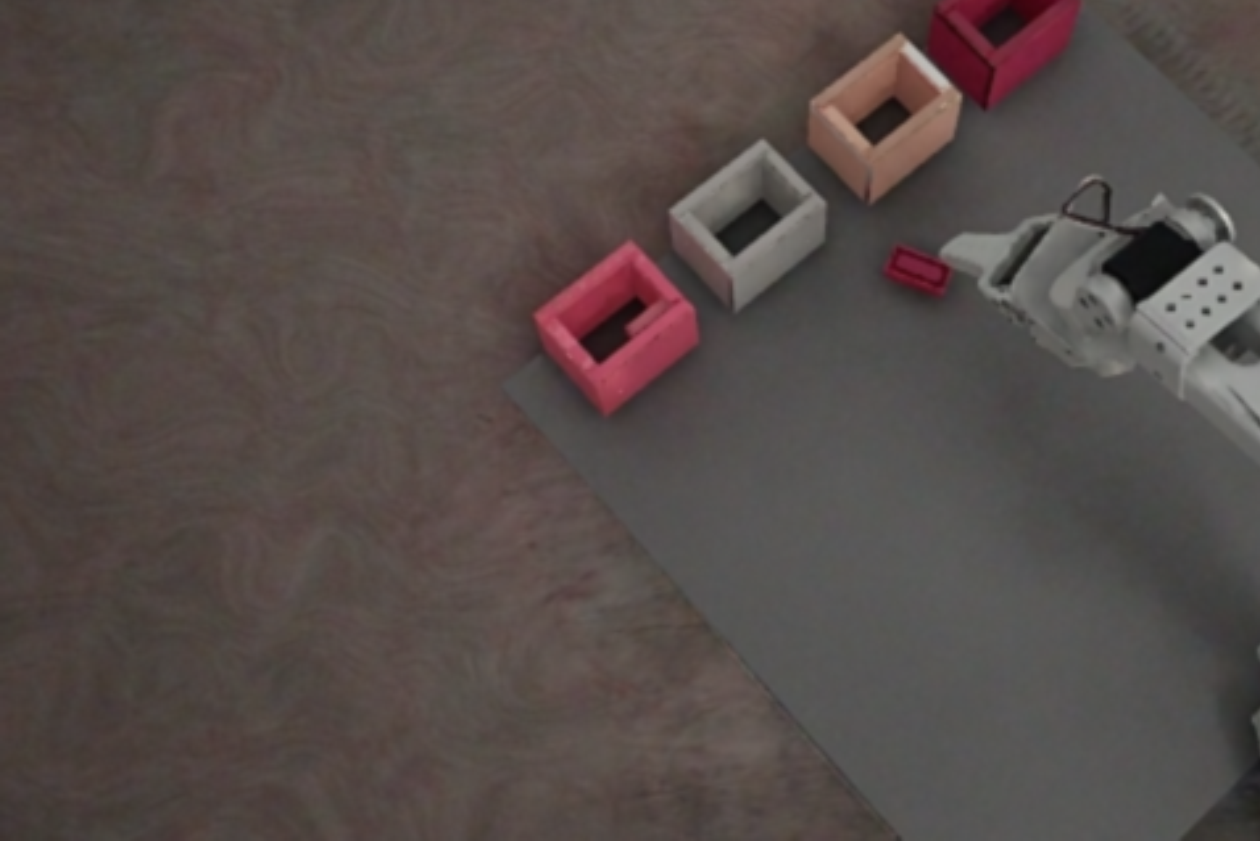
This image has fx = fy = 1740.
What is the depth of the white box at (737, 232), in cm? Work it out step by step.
Real span ≈ 7.5 cm
Edges: (693, 268), (803, 180)
Span in pixels = √((803 - 693)² + (268 - 180)²) = 141 px
Distance from the camera = focal length × real span / span in pixels = 1740 × 7.5 / 141 = 92.6 cm
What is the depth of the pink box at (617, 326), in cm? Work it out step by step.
Real span ≈ 6.9 cm
Edges: (564, 369), (671, 283)
Span in pixels = √((671 - 564)² + (369 - 283)²) = 137 px
Distance from the camera = focal length × real span / span in pixels = 1740 × 6.9 / 137 = 87.6 cm
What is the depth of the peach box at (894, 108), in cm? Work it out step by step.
Real span ≈ 7.7 cm
Edges: (827, 163), (940, 71)
Span in pixels = √((940 - 827)² + (163 - 71)²) = 146 px
Distance from the camera = focal length × real span / span in pixels = 1740 × 7.7 / 146 = 91.8 cm
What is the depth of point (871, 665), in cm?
83.9
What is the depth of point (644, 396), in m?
0.88
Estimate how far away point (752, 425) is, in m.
0.88
